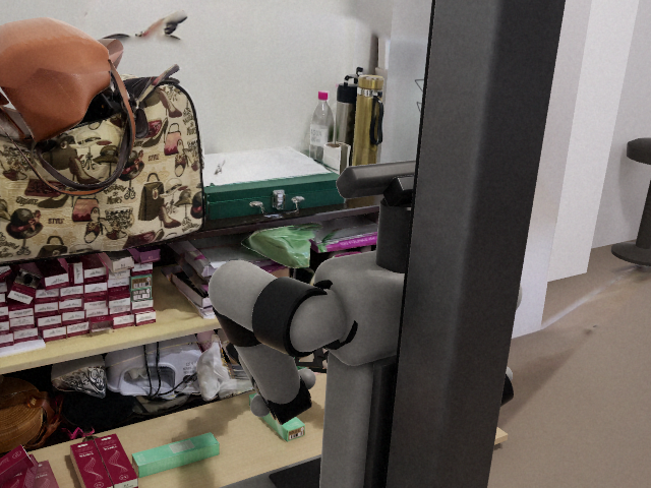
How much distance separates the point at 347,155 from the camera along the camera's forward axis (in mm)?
2017

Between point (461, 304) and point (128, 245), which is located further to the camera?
point (128, 245)

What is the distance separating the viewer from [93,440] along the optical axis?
1585 mm

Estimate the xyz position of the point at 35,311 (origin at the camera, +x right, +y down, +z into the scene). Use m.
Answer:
(-0.605, 0.141, 1.563)

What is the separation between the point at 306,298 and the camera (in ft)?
3.13

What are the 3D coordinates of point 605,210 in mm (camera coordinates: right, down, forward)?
(1127, -133, 3007)

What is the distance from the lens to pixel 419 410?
0.95 meters

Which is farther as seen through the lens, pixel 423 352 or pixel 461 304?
pixel 423 352

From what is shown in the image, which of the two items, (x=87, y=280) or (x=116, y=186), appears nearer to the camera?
(x=116, y=186)

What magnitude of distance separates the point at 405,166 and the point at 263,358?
34.3 cm

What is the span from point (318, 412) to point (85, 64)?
95.6 centimetres

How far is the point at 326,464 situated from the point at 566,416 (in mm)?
965

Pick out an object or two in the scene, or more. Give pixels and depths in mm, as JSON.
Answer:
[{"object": "tan leather handbag", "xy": [77, 68], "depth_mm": 1245}, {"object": "water bottle", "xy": [320, 124], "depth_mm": 1943}, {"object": "green box", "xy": [208, 449], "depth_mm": 1583}, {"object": "green case", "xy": [270, 201], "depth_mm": 1746}]

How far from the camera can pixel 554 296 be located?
256.7 cm

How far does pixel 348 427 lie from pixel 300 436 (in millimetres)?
653

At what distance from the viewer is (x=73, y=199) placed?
138.4cm

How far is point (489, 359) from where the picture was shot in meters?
0.93

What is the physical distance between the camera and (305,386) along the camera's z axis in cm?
121.0
